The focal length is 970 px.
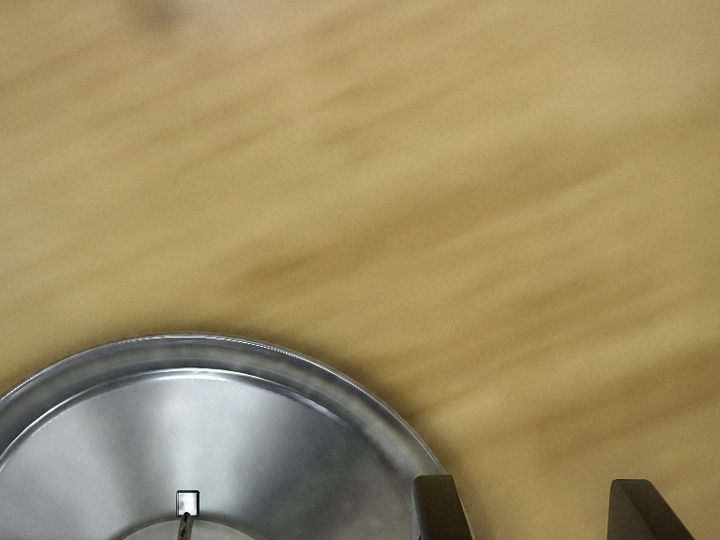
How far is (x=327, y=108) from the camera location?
186 mm

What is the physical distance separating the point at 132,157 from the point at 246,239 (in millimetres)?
27

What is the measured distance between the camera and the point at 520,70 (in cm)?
18.6

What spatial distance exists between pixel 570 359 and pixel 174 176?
88 millimetres

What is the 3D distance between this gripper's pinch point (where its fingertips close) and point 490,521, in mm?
40

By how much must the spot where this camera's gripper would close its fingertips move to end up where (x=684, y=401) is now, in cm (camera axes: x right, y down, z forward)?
(3.8, -1.7, 3.4)

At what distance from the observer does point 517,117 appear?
188 millimetres

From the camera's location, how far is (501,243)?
0.633 feet

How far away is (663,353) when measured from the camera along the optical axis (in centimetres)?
19.9

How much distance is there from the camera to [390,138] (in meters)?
0.19

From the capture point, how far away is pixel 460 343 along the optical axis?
0.647 ft

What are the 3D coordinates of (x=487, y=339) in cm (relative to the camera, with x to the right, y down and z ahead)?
(2.6, 1.4, 19.7)

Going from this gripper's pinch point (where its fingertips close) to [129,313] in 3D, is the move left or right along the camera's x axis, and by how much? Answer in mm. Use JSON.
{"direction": "left", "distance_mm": 76}

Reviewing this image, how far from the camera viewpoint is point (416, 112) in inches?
7.36

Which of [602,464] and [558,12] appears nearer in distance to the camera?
[558,12]

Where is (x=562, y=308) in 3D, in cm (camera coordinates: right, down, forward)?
(4.1, 0.8, 19.6)

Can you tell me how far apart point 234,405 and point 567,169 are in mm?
82

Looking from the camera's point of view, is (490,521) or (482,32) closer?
(482,32)

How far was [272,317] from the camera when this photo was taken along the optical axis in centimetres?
19.5

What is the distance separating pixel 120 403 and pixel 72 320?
0.064 feet

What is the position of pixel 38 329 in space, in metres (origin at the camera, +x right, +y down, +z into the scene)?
(-0.065, 0.012, 0.195)

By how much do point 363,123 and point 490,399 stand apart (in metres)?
0.06

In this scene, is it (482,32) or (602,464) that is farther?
(602,464)

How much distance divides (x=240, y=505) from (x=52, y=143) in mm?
81
